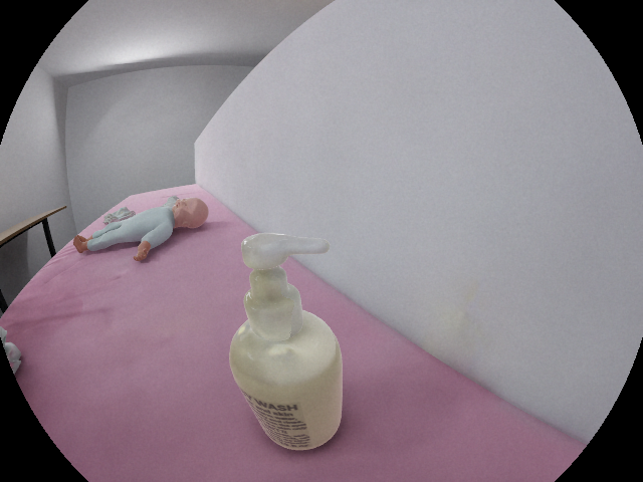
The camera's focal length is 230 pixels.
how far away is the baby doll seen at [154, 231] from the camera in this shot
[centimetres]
53.0 cm
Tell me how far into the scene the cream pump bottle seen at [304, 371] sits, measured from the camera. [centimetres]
10.3 cm
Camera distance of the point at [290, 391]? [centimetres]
9.9 cm
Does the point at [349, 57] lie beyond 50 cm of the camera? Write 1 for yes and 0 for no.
0
